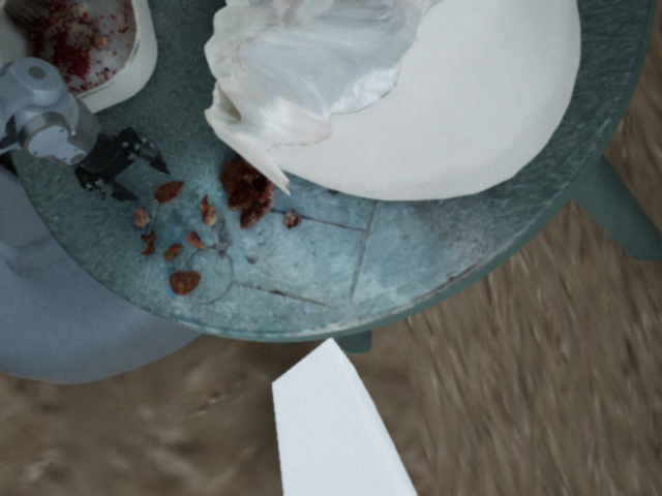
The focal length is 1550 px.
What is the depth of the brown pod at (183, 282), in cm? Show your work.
True span ≈ 3.6 cm
Endpoints: (169, 282), (197, 282)
Span in pixels = 197 - 169 = 28 px
Distance = focal length * true span / span in pixels = 1550 * 3.6 / 28 = 199.3 cm
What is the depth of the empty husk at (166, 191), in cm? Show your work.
True span ≈ 4.4 cm
Endpoints: (154, 200), (181, 181)
Span in pixels = sqrt((181 - 154)^2 + (200 - 181)^2) = 33 px
Distance = focal length * true span / span in pixels = 1550 * 4.4 / 33 = 206.7 cm
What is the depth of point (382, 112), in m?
1.62
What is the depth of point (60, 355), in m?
2.65
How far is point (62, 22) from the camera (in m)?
2.16
